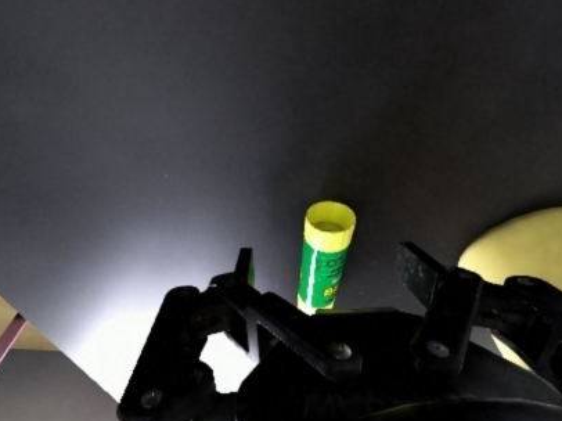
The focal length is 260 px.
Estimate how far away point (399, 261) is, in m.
0.15
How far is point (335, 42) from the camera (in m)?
0.11
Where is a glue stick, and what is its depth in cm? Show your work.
Position in the image: (319, 283)
Opposite edges: (303, 251), (345, 257)
Size in pixels = sqrt((345 - 303)^2 + (257 - 251)^2) = 42 px
Physical size: about 2.7 cm
Depth = focal length * physical size / size in pixels = 260 * 2.7 / 42 = 16.7 cm
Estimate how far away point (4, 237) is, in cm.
20.2
